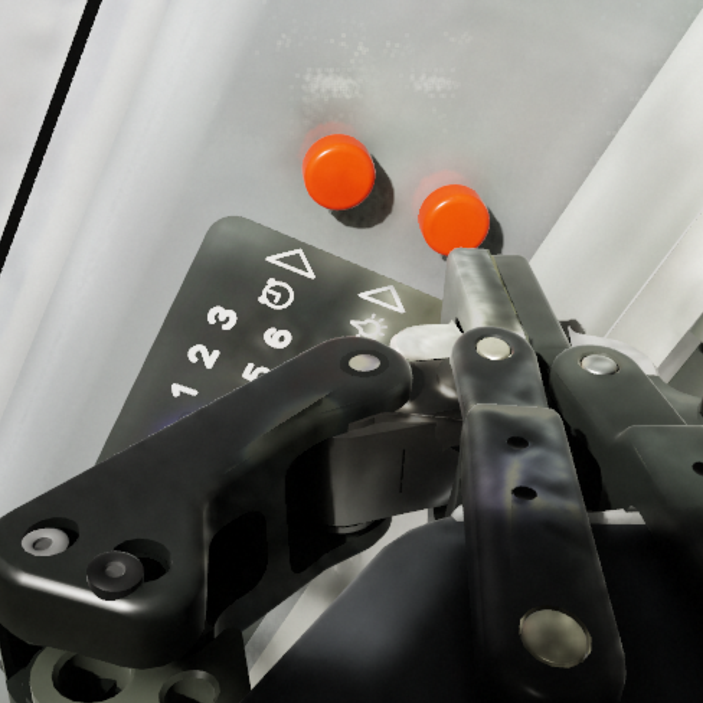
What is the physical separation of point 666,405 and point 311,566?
0.163ft

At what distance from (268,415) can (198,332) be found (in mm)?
103

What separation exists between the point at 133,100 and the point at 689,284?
0.119 metres

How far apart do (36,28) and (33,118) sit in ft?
0.061

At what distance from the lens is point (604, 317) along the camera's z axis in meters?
0.197

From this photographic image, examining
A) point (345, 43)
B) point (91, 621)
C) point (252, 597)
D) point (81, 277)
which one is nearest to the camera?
point (91, 621)

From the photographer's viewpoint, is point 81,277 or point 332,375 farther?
point 81,277

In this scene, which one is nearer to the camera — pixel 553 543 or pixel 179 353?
pixel 553 543

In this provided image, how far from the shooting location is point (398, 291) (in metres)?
0.208

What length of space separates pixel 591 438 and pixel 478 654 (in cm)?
4.3

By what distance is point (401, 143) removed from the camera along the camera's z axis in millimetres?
189

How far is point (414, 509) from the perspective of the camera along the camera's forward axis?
0.413 ft

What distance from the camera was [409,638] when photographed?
8.4 cm

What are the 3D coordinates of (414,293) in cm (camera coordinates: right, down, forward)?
(1.4, -1.3, 20.9)

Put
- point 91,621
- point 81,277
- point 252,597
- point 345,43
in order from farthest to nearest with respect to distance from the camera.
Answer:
point 81,277, point 345,43, point 252,597, point 91,621

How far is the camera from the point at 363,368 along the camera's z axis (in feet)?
0.393

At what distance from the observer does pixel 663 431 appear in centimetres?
10.2

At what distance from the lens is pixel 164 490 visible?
9.4 cm

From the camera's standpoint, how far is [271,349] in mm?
212

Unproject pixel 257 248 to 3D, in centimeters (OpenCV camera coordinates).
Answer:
(-2.0, -2.2, 19.8)

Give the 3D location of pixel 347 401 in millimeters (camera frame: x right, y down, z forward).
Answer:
(0, 6, 114)

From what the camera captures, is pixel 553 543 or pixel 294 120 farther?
pixel 294 120

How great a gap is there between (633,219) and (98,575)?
0.146m
